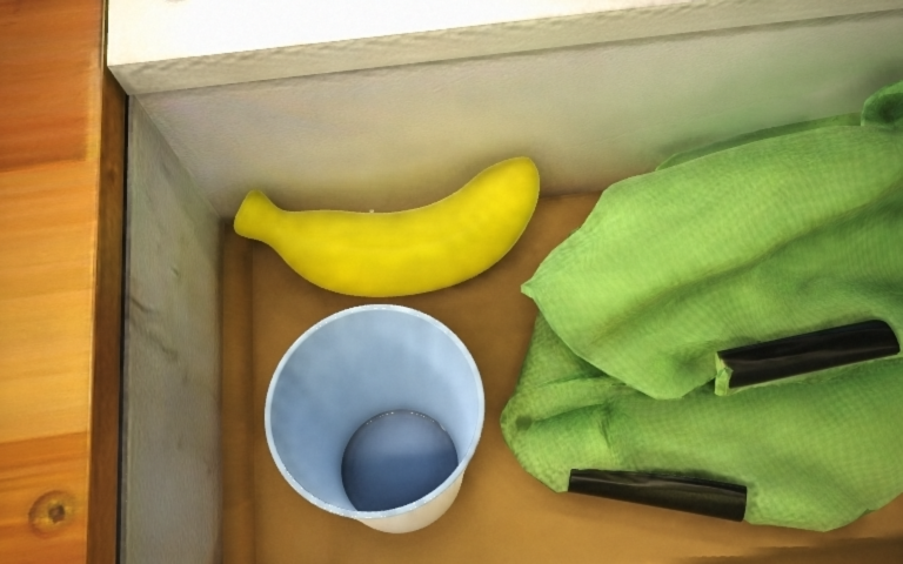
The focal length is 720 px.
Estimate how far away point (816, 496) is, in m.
0.207
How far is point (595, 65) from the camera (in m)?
0.197
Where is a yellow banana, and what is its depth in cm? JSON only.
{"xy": [417, 266], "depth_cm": 22.9}
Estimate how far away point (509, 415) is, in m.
0.220
